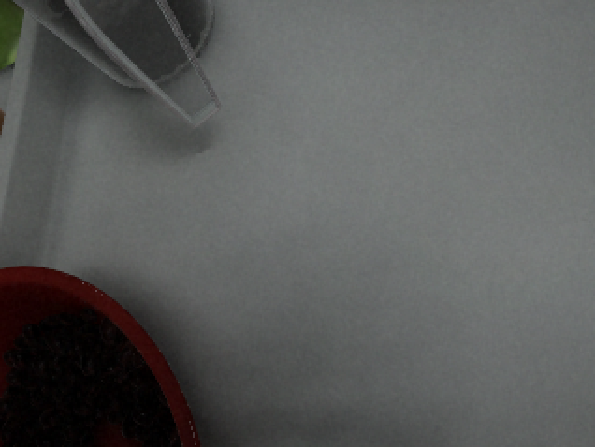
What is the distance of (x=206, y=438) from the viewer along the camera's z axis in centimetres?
15.8

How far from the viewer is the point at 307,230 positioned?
0.172 metres

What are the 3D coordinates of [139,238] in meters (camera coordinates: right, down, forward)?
(-0.084, 0.008, 0.182)

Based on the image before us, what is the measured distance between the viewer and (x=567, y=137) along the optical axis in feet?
0.550

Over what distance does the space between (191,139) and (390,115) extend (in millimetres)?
91

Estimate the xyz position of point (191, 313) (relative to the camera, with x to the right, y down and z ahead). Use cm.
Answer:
(-5.3, 4.3, 17.1)

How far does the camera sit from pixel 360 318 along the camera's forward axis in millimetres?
162

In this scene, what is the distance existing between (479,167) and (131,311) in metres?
0.163

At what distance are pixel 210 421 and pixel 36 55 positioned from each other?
208 millimetres

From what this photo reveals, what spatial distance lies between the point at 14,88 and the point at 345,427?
231 mm

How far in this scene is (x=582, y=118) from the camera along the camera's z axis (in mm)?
168

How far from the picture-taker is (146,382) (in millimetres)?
140

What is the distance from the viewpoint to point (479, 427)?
150 millimetres

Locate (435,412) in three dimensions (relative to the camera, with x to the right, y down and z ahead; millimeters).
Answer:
(47, 72, 152)

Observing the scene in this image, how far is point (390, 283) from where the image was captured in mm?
164

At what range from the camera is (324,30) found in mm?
190

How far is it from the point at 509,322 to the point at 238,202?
0.115 m

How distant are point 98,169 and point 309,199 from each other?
11.7 centimetres
